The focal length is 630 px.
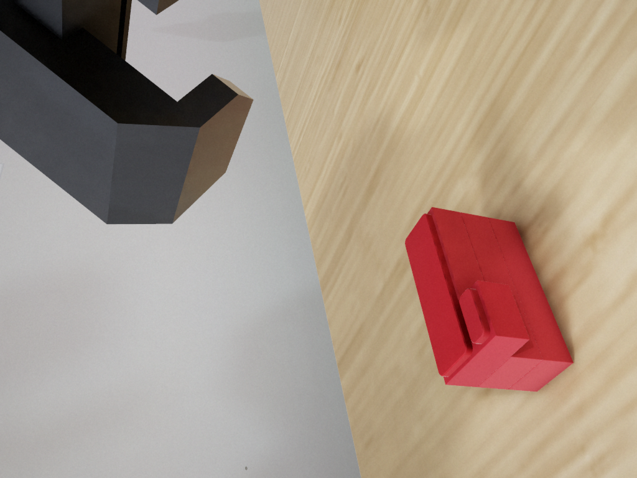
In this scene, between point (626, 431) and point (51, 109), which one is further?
point (626, 431)

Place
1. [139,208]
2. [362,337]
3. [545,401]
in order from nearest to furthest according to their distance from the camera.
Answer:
[139,208] < [545,401] < [362,337]

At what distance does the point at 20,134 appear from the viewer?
0.119 metres

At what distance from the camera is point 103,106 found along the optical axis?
0.322 feet

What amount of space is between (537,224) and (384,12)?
171 mm

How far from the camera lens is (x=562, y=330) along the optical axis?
0.542ft

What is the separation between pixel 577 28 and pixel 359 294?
0.151 m

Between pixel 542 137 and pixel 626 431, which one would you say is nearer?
pixel 626 431

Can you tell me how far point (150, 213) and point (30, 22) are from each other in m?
0.040

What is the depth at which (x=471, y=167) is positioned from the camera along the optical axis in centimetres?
21.7

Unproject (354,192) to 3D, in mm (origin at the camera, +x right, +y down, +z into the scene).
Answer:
(18, -23, 313)

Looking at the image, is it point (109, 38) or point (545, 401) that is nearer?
point (109, 38)

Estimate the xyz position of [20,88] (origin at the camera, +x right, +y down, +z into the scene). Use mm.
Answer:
(-51, -26, 107)

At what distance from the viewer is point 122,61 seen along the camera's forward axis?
0.103 m

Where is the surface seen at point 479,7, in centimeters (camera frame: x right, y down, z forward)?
(5.8, -8.4, 22.7)

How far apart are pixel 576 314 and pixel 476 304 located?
0.031 m

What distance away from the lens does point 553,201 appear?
0.575 ft

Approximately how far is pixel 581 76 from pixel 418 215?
89 millimetres

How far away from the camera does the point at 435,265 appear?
17.0 cm

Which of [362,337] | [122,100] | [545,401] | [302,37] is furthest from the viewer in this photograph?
[302,37]

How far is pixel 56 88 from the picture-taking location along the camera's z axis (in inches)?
3.96

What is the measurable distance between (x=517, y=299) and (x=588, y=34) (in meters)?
0.075

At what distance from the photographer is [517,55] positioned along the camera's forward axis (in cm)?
20.2
